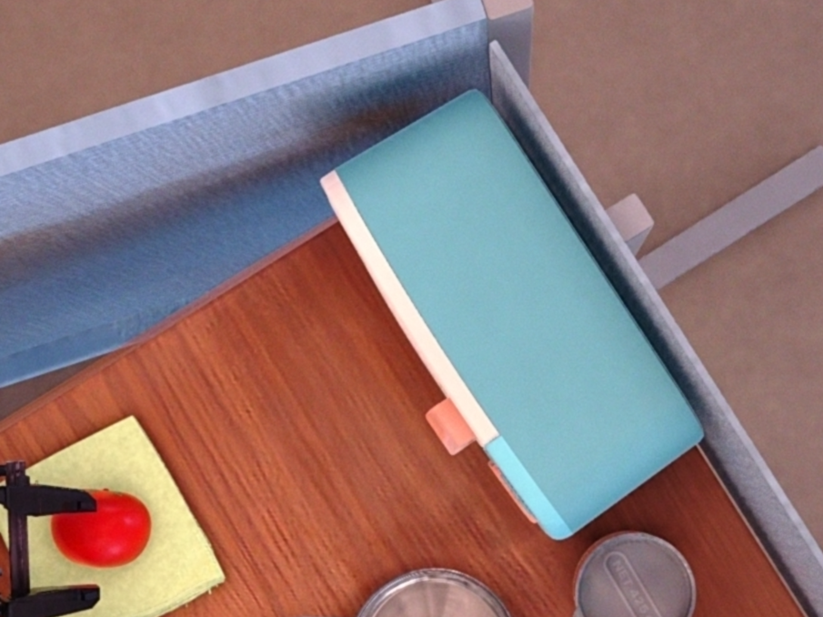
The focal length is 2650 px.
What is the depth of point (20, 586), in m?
1.450
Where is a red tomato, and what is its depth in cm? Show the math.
Location: (125, 525)
Opposite edges: (50, 528), (150, 528)
Apparent size = 150 − 50 = 100 px
Physical size ≈ 5.7 cm
Distance from the camera = focal length × physical size ÷ apparent size = 2650 × 5.7 ÷ 100 = 151.1 cm
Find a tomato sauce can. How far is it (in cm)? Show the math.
Location: (647, 614)
Opposite edges: (572, 592), (695, 592)
Apparent size = 695 − 572 = 123 px
Physical size ≈ 6.7 cm
Distance from the camera = focal length × physical size ÷ apparent size = 2650 × 6.7 ÷ 123 = 144.3 cm
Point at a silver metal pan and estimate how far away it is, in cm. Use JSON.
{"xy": [458, 602], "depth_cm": 152.8}
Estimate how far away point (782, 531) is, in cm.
142.2
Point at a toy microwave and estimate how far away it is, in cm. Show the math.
Location: (567, 343)
Opposite edges: (380, 142), (617, 501)
Apparent size = √((617 − 380)² + (501 − 142)²) = 430 px
Physical size ≈ 22.7 cm
Distance from the camera = focal length × physical size ÷ apparent size = 2650 × 22.7 ÷ 430 = 139.9 cm
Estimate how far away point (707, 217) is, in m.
2.240
